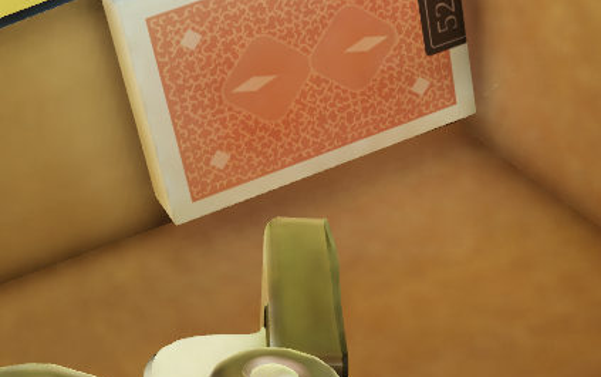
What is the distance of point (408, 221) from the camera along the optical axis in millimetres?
385

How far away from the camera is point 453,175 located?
40.2 cm

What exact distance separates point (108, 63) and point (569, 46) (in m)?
0.12

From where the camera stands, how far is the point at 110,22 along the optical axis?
0.37 metres

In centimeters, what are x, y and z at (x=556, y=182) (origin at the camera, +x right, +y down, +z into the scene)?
(6.7, -0.2, 38.0)

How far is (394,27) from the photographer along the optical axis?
38.5cm

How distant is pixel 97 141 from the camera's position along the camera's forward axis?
38.7 centimetres

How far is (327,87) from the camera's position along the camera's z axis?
1.264 feet

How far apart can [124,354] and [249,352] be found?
231 millimetres

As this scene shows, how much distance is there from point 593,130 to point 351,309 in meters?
0.07

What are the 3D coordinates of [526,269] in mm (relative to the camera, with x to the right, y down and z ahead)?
(55, 20, 354)

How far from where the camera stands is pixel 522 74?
1.240 feet

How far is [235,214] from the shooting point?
0.41 meters

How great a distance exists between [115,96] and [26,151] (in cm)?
2.7

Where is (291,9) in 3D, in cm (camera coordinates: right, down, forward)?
(-0.2, -4.6, 37.1)

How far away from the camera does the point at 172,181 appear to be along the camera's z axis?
380 millimetres
